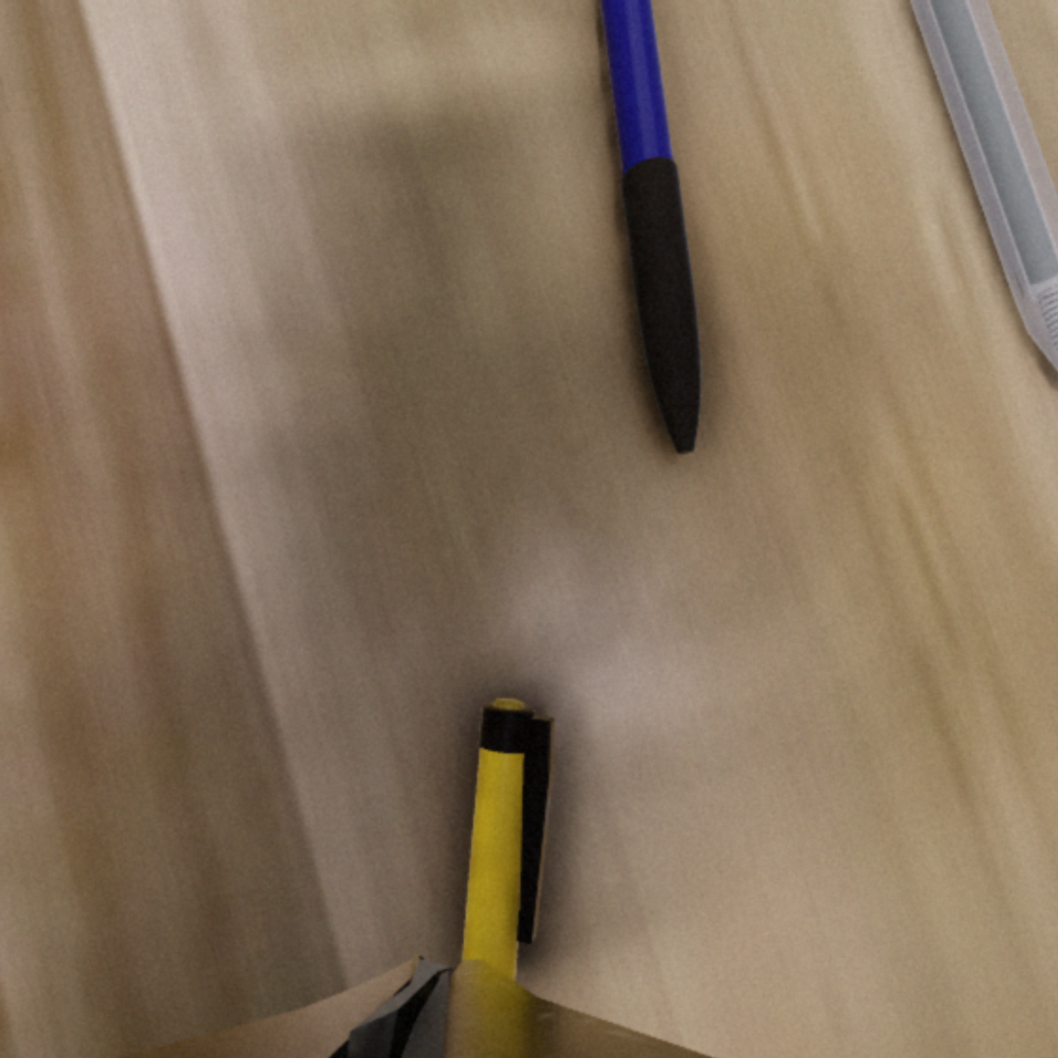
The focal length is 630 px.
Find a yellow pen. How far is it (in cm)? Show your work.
Position in the image: (506, 750)
Edges: (473, 836), (546, 842)
Apparent size = sqrt((546 - 473)**2 + (842 - 836)**2) = 73 px
True size ~ 1.3 cm
Distance from the camera = focal length * true size / apparent size = 630 * 1.3 / 73 = 11.2 cm
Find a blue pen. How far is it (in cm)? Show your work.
Position in the image: (659, 216)
Edges: (626, 229), (685, 221)
Apparent size = sqrt((685 - 626)**2 + (229 - 221)**2) = 60 px
True size ~ 1.1 cm
Distance from the camera = focal length * true size / apparent size = 630 * 1.1 / 60 = 11.6 cm
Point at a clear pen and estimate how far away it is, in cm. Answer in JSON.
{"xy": [1005, 197], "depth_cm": 12.2}
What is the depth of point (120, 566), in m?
0.122
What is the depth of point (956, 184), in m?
0.131
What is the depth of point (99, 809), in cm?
11.9
